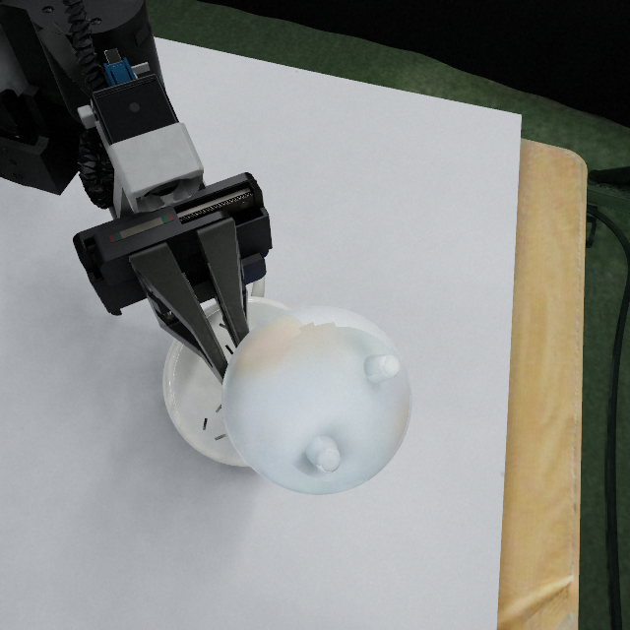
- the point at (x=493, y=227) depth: 56.3 cm
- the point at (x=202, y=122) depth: 59.9 cm
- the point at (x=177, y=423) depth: 39.1 cm
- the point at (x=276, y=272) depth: 51.7 cm
